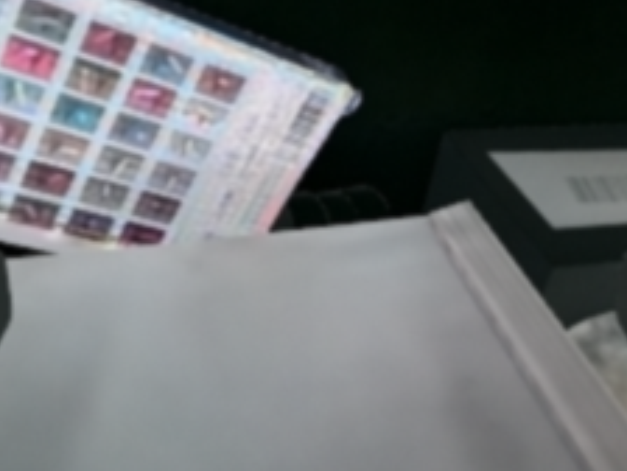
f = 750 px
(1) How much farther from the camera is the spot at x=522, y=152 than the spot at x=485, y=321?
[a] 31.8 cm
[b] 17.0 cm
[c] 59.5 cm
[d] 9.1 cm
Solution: d
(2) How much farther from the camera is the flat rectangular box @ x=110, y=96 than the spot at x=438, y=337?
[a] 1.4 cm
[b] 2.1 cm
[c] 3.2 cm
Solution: c
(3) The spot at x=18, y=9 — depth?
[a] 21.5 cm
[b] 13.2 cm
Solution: a
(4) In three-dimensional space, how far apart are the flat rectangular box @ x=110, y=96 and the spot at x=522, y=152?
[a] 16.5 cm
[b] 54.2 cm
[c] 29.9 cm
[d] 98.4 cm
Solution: a
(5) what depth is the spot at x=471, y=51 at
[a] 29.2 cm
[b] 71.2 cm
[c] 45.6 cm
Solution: a
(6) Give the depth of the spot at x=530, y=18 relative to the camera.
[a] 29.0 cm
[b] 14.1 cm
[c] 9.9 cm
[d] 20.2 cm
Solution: a
